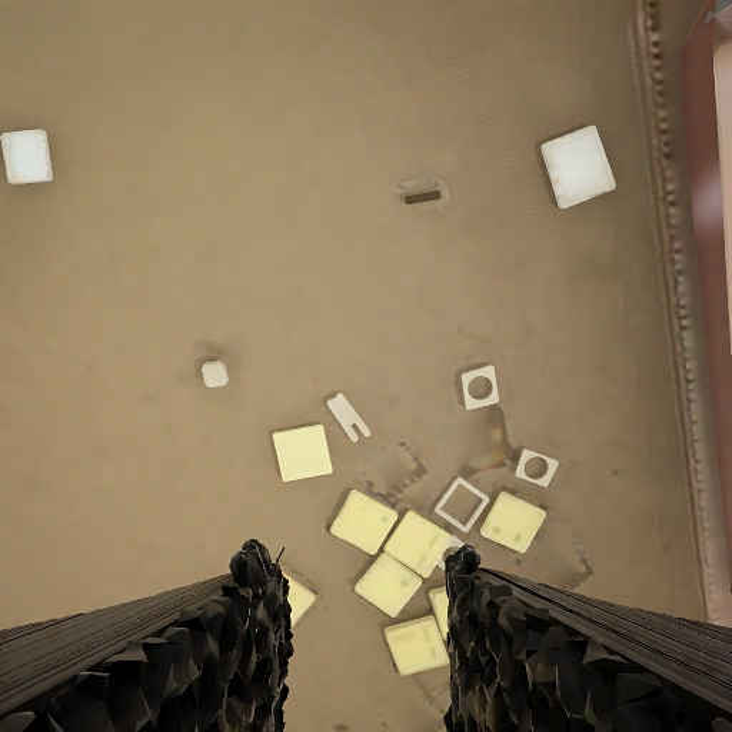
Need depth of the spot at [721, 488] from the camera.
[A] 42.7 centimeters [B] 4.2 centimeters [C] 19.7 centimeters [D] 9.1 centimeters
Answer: [C]
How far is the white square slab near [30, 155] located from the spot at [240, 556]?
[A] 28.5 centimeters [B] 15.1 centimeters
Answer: [B]
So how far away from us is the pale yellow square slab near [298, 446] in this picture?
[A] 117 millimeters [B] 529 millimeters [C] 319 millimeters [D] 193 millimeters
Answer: [D]
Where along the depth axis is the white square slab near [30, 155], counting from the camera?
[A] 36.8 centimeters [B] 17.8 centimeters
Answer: [B]
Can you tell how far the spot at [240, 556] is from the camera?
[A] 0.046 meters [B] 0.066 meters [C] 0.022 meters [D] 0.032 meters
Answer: [B]
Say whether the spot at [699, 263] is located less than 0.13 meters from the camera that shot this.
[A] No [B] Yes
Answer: [A]
